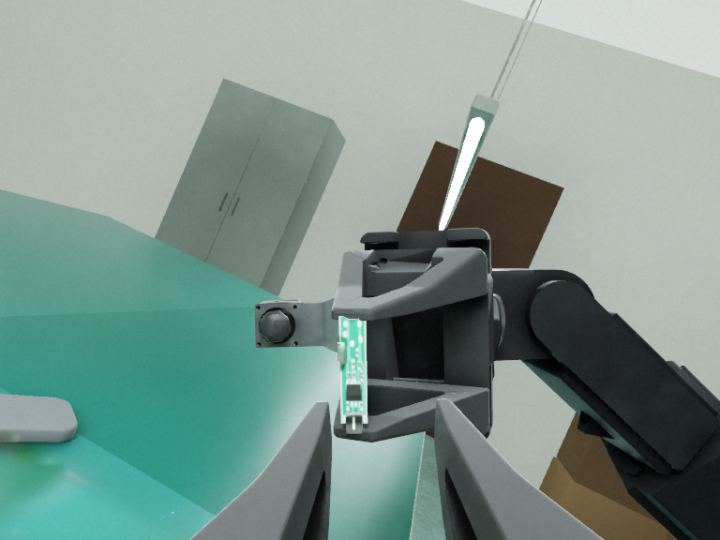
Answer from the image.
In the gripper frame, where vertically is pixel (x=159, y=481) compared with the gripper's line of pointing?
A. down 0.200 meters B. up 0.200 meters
A. down 0.200 meters
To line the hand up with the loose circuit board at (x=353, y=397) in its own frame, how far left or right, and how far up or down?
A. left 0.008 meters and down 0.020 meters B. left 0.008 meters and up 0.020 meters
A. left 0.008 meters and down 0.020 meters
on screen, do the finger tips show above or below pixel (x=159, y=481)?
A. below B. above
B. above
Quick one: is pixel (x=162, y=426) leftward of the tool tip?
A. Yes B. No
A. Yes
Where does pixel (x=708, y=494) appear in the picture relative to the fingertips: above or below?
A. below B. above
A. below
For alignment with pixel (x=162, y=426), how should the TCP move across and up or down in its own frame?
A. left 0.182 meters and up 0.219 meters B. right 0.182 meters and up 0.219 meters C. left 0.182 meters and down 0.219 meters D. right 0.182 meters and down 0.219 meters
C. left 0.182 meters and down 0.219 meters
